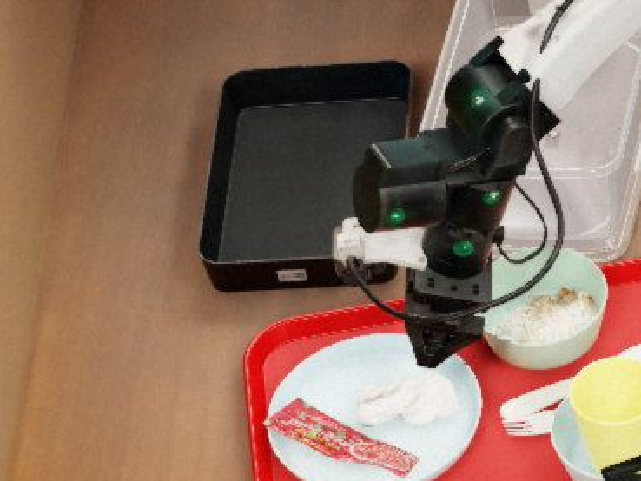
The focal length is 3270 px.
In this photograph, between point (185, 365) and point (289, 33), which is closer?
point (185, 365)

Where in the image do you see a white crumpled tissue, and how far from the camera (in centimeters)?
(426,407), 280.1 centimeters

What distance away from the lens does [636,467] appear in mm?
2470

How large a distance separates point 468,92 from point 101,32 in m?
0.762

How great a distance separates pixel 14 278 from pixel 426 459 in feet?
1.402

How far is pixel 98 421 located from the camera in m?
2.875

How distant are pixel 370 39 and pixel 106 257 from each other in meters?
0.368

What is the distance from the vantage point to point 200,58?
3.217 meters

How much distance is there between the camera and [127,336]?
2948 millimetres

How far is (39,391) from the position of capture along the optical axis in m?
2.913

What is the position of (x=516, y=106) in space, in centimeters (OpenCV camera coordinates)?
(15.4, -10.5, 256.8)

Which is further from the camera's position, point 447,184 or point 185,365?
point 185,365

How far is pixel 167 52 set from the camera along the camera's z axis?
3.230m

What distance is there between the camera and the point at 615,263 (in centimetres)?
289.2

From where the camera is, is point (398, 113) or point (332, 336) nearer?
point (332, 336)

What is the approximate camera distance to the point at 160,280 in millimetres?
2994

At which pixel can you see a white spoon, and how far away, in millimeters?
[513, 407], 2795 millimeters

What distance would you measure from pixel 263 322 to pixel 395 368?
0.480 ft

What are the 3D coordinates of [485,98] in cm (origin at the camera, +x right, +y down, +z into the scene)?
(13.0, -11.2, 257.7)
